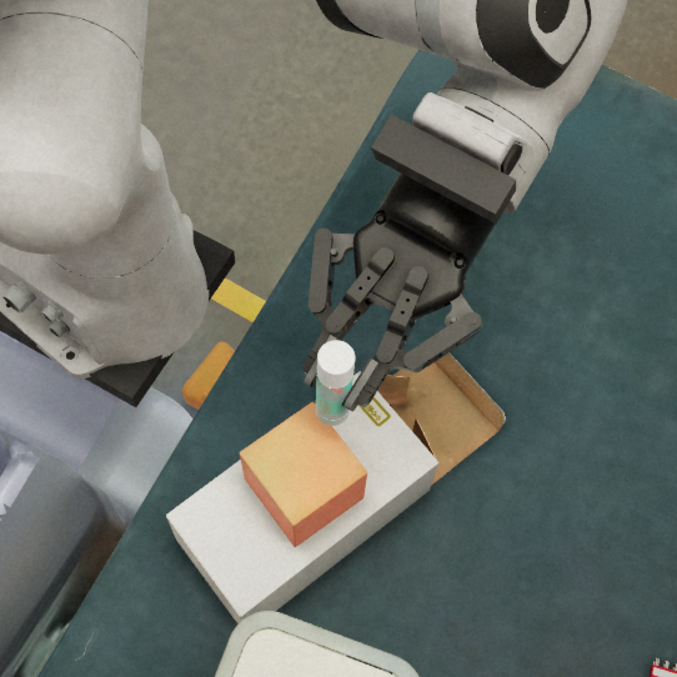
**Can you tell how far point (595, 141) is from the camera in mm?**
1129

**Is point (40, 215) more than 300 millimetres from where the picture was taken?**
yes

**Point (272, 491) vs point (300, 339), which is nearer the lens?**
point (272, 491)

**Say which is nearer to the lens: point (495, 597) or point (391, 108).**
point (495, 597)

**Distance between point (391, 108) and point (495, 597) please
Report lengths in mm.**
496

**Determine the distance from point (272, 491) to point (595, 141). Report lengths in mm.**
530

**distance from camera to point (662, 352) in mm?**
1037

